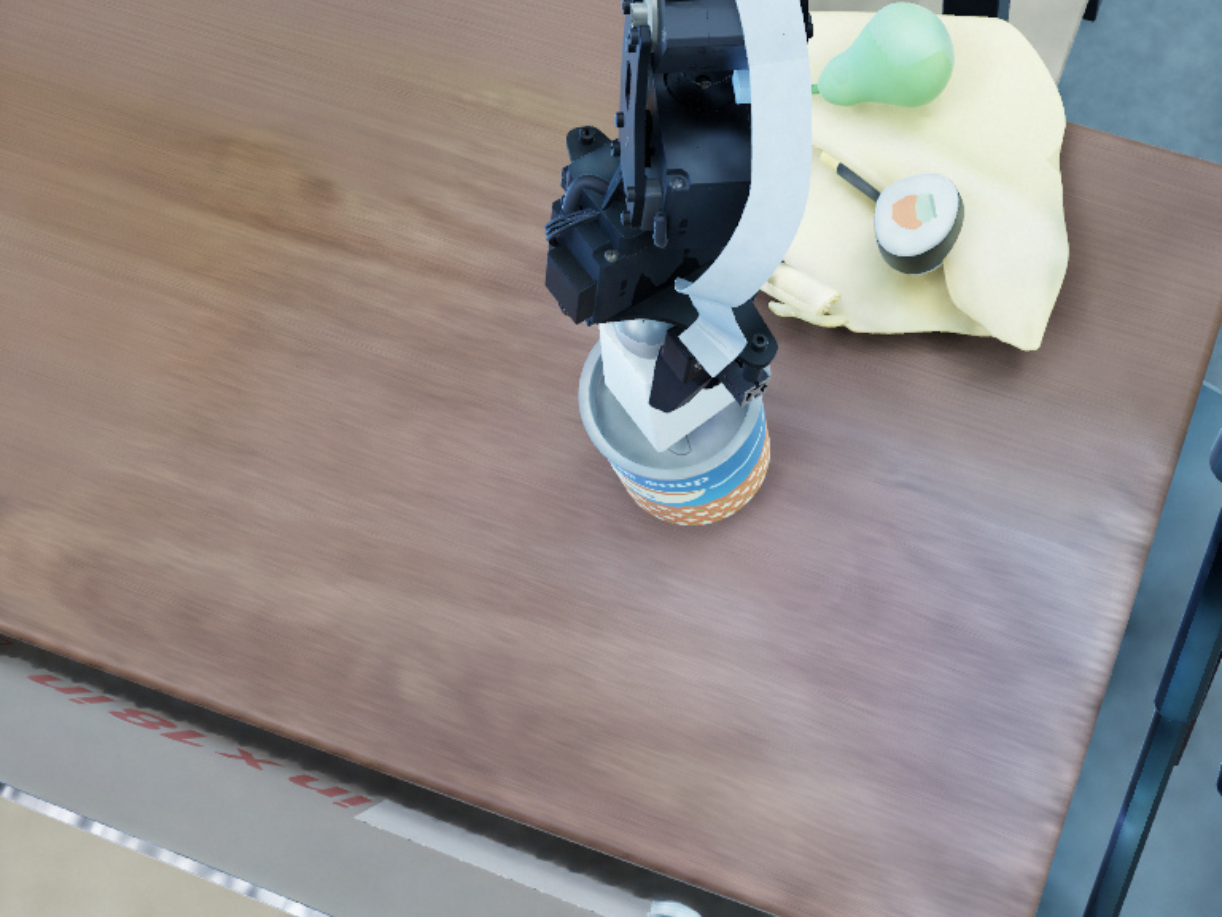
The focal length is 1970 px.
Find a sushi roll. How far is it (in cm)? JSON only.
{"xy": [926, 231], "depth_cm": 74.6}
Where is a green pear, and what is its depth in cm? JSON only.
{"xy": [895, 66], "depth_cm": 76.1}
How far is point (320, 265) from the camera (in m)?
0.83
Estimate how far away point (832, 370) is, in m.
0.78
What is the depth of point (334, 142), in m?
0.85
